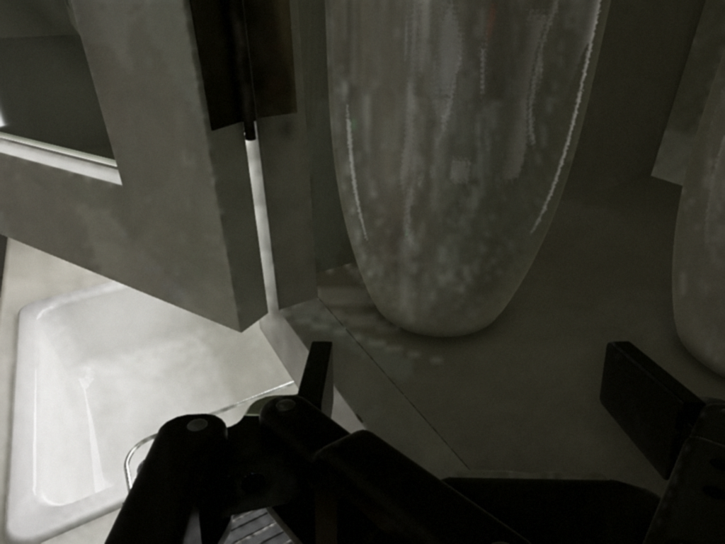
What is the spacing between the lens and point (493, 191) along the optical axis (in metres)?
0.156

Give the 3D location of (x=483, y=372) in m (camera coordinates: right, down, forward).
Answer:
(0.048, 0.039, 0.190)

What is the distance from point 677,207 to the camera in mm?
323

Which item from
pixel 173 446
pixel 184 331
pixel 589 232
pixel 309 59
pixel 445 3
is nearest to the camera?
pixel 173 446

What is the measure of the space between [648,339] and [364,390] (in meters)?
0.124

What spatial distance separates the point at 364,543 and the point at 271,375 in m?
1.100

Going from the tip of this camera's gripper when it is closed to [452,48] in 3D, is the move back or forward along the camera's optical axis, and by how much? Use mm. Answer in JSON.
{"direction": "back", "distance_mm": 34}

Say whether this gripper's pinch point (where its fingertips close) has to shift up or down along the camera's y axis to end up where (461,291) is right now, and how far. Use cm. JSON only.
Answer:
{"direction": "up", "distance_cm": 2.1}

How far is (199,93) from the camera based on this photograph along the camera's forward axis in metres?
0.158

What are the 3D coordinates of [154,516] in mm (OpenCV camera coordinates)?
(-34, 40, 79)

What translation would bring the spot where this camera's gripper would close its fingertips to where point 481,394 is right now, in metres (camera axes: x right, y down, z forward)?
(0.010, 0.017, 0.012)

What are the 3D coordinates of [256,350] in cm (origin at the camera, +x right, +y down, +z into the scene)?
(-27.0, 20.0, 123.5)

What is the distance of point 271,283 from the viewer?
0.743 ft

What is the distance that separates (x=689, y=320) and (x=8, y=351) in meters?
1.159

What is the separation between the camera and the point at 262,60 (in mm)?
172

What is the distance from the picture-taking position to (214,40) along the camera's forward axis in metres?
0.157

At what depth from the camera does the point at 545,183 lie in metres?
0.162

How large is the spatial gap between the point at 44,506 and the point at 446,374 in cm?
73.9

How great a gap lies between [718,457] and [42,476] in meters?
0.896

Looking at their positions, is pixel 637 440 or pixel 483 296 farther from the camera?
pixel 483 296

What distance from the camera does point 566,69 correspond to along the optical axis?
0.466 ft

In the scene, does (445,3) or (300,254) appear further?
(300,254)

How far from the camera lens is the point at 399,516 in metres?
0.075

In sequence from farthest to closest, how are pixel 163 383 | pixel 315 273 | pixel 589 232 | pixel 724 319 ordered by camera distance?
pixel 163 383 > pixel 589 232 > pixel 315 273 > pixel 724 319

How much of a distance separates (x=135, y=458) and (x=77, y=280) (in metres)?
0.489

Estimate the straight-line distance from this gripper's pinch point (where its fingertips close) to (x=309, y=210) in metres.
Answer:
0.090

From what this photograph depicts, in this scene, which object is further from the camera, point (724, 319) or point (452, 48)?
point (724, 319)
